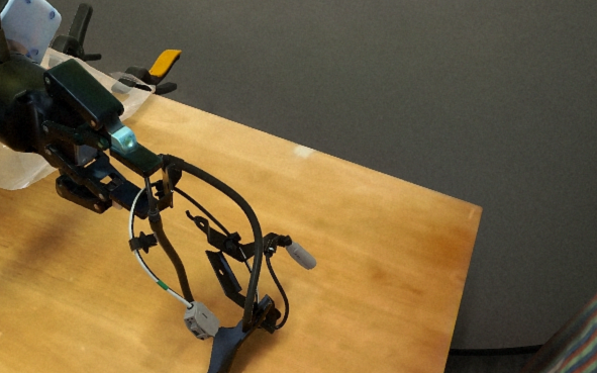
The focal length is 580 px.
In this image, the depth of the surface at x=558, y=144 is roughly 38.1 inches.
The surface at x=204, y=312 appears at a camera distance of 19.3 inches.
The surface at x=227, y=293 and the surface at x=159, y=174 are 11.0 inches apart.
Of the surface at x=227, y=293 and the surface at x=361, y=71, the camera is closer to the surface at x=227, y=293.
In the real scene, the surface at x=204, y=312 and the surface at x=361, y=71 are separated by 26.1 inches, point to point.
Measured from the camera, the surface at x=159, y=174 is 30.1 inches away.
